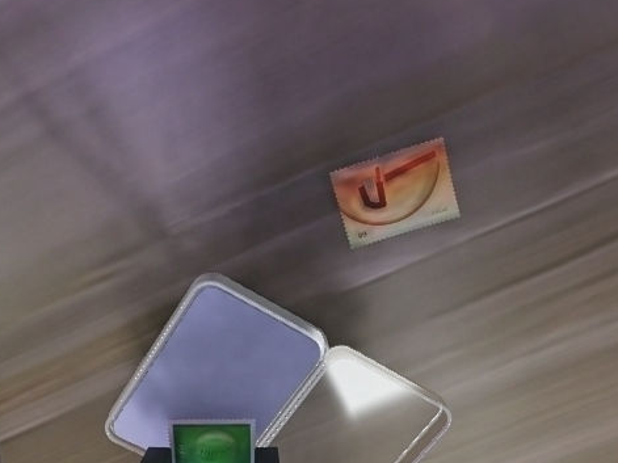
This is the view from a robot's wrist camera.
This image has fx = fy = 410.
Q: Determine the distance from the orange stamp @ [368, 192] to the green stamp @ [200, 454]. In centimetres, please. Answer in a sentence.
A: The distance separating the orange stamp @ [368, 192] and the green stamp @ [200, 454] is roughly 10.8 centimetres.
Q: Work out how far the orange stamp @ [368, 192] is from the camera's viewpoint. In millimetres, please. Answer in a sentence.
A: The distance between the lens and the orange stamp @ [368, 192] is 147 millimetres.
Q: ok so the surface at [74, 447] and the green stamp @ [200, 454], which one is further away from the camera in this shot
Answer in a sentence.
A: Of the surface at [74, 447] and the green stamp @ [200, 454], the one farther from the camera is the surface at [74, 447].
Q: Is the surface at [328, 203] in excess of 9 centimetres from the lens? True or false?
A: True
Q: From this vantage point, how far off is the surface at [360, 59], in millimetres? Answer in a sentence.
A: From where the picture was taken, the surface at [360, 59] is about 131 millimetres away.
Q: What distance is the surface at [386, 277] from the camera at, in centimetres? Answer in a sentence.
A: The surface at [386, 277] lies at roughly 16.2 centimetres from the camera.
